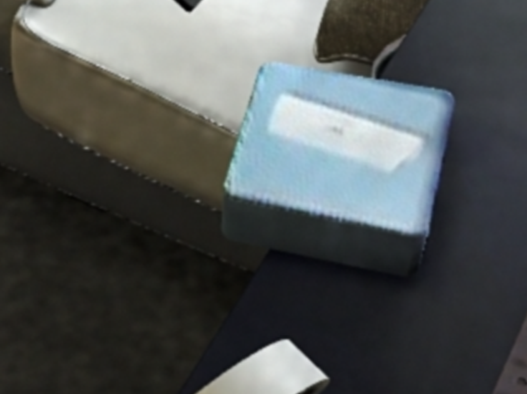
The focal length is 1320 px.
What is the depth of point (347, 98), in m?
0.807
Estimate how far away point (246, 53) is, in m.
1.359
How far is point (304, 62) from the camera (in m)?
1.357
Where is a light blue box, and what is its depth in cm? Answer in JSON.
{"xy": [370, 156], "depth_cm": 77.9}
